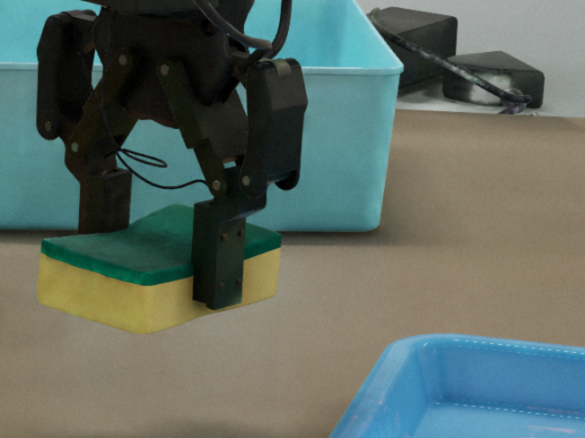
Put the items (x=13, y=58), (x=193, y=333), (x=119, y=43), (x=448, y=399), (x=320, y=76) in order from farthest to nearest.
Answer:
(x=13, y=58)
(x=320, y=76)
(x=193, y=333)
(x=448, y=399)
(x=119, y=43)

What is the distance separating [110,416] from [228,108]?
182 millimetres

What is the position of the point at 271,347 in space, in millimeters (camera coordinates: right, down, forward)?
(-11, 68, 1513)

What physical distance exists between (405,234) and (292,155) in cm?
46.2

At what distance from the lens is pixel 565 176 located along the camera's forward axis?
1898 millimetres

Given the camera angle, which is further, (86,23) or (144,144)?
(144,144)

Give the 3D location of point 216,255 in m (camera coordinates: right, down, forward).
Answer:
(-0.035, 0.017, 1.304)

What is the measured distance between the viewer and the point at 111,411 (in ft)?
4.61

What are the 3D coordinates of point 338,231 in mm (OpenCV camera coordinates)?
(28, 8, 1738)

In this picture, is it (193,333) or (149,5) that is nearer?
(149,5)

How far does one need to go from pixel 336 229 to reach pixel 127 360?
0.935ft

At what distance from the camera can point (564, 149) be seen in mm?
1971

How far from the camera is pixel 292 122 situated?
128.1cm

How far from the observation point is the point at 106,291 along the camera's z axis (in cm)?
129.7

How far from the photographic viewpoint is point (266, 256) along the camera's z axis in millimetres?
1350

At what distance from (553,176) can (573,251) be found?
0.598 feet

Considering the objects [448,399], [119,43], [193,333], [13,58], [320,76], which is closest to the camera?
[119,43]

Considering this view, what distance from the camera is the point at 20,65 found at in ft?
5.49

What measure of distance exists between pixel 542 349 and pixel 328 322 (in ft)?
0.57

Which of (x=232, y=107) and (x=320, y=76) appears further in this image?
(x=320, y=76)

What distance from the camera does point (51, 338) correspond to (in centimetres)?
151.4

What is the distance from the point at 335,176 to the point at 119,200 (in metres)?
0.39

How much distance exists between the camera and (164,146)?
67.08 inches
